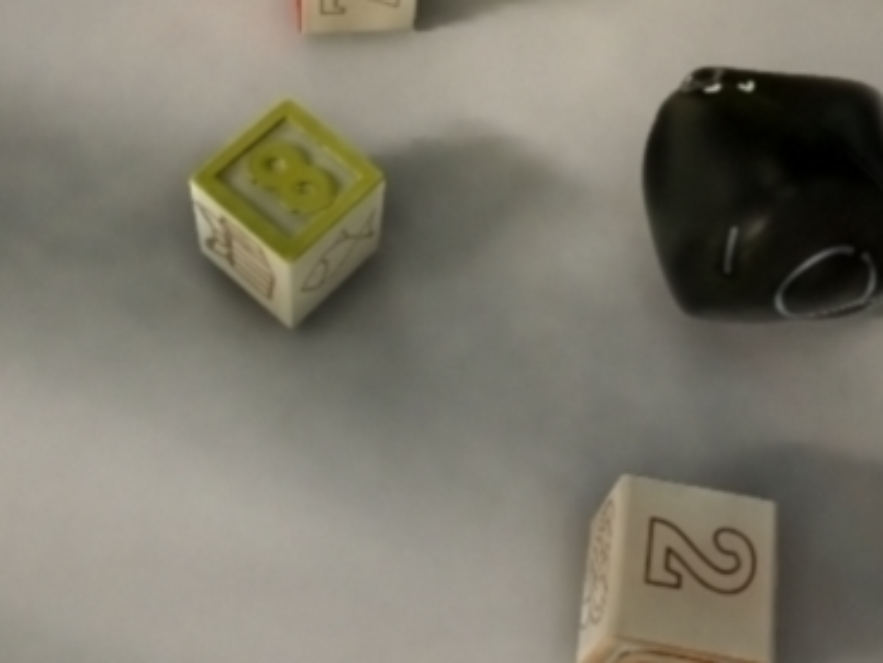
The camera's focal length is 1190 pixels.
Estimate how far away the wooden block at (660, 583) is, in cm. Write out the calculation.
Physical size ≈ 3.7 cm
Edges: (586, 576), (774, 596)
Size in the image = sqrt((774 - 586)^2 + (596 - 576)^2) = 189 px
Distance = focal length * physical size / size in the image = 1190 * 3.7 / 189 = 23.3 cm
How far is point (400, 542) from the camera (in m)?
0.244
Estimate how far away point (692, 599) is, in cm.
21.2
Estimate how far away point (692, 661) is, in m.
0.213
